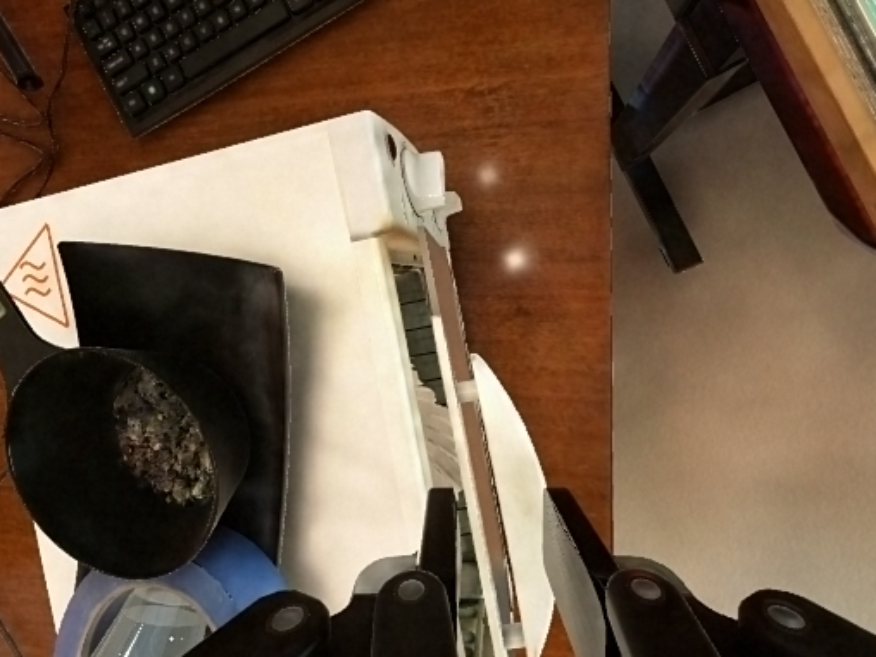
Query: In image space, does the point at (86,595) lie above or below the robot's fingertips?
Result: Below.
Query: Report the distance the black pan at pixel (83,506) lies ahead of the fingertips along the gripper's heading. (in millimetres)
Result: 62 mm.
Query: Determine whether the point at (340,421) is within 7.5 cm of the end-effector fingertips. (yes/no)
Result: No.
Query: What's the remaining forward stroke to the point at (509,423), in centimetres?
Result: 8.0 cm.
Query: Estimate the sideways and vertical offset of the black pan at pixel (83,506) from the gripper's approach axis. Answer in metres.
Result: Left by 0.163 m / down by 0.027 m.
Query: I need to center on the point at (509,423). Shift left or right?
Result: Right.
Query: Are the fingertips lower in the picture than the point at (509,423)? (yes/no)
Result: Yes.
